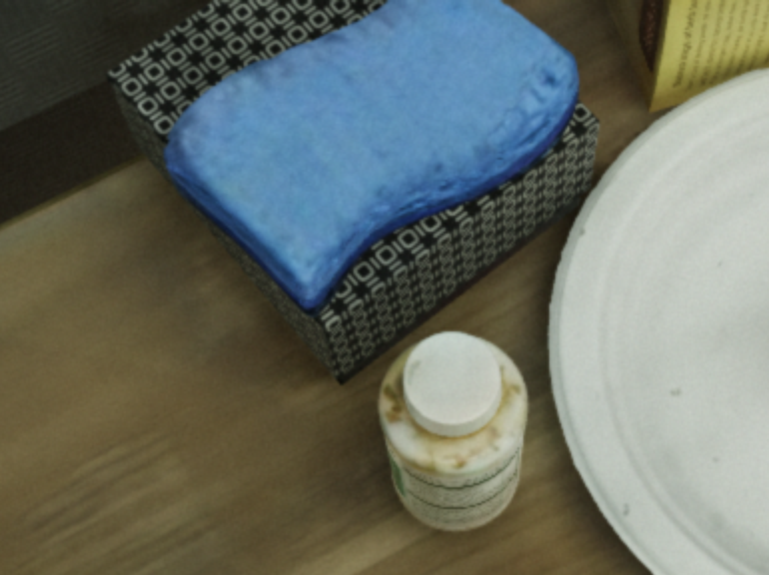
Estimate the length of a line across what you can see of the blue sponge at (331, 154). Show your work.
Physical size ~ 11.1 cm
Edge pixels: (221, 231), (527, 20)
Size in the image = sqrt((527 - 221)**2 + (231 - 20)**2) = 372 px
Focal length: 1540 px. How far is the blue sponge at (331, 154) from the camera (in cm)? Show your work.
Depth = focal length * physical size / size in the image = 1540 * 11.1 / 372 = 46.0 cm
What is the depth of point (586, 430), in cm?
48.9
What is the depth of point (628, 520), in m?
0.480
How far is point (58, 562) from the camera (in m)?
0.495
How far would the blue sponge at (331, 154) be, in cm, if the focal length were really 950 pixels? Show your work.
Depth = focal length * physical size / size in the image = 950 * 11.1 / 372 = 28.3 cm
